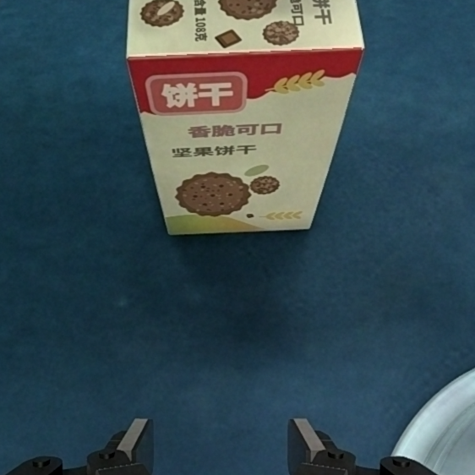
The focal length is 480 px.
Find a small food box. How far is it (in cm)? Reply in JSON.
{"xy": [259, 112], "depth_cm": 22.7}
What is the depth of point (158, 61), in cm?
19.8
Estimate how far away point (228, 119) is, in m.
0.231
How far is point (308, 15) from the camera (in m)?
0.203
